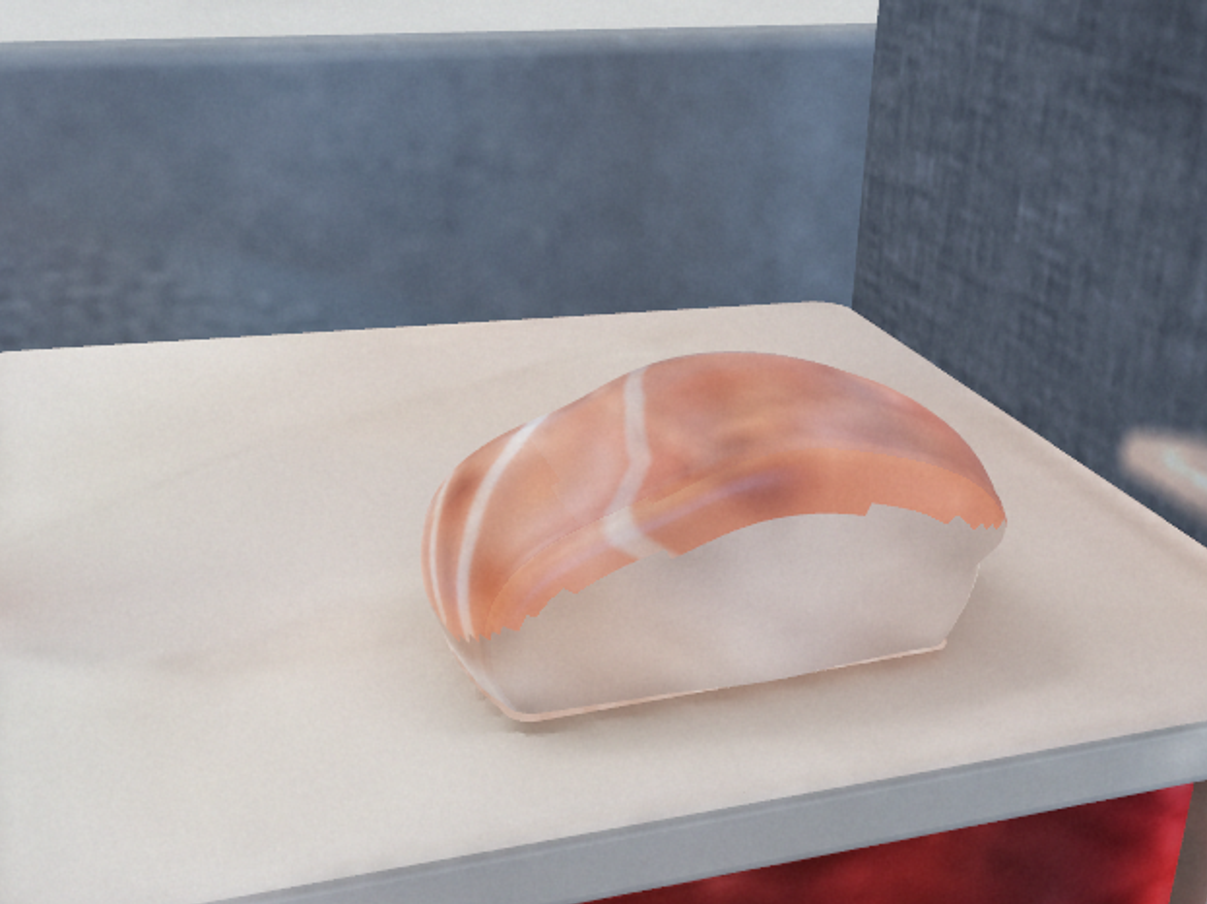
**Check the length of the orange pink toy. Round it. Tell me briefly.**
The estimate for the length of the orange pink toy is 6cm.

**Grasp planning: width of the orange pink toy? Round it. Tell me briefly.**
Edge to edge, the orange pink toy spans 3cm.

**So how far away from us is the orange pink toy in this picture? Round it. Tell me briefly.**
The distance between the lens and the orange pink toy is 16cm.

